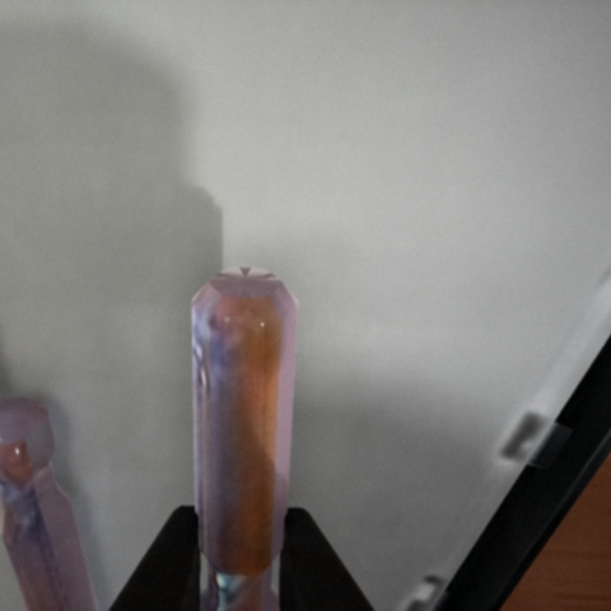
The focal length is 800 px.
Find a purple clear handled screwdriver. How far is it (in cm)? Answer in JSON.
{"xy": [28, 434], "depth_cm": 11.1}
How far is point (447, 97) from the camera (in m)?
0.096
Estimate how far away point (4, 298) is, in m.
0.109
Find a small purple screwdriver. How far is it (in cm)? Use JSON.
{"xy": [252, 365], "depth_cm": 8.7}
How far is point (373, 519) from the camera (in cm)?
12.7
